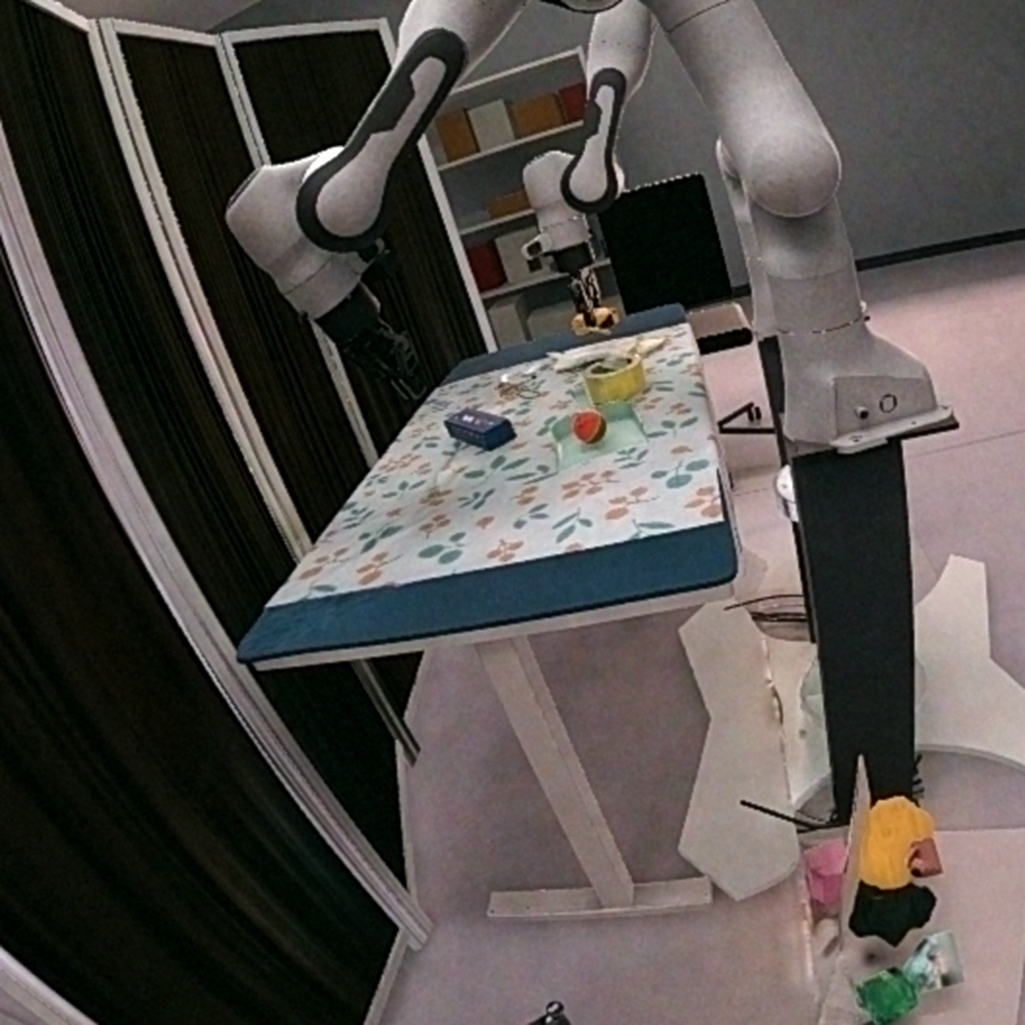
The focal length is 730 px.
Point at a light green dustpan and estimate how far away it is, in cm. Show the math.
Position in the image: (621, 423)
Opposite edges: (550, 437), (634, 408)
Apparent size = √((634 - 550)² + (437 - 408)²) = 89 px
True size ≈ 13.7 cm
Depth = focal length × true size / apparent size = 730 × 13.7 / 89 = 112.4 cm
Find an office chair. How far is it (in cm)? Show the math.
Position in the image: (663, 264)
Opposite edges: (610, 260), (718, 233)
Apparent size = √((718 - 610)² + (260 - 233)²) = 111 px
True size ≈ 41.3 cm
Depth = focal length × true size / apparent size = 730 × 41.3 / 111 = 271.6 cm
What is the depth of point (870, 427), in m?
0.83
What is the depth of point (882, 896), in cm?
83.6
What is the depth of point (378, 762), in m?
1.39
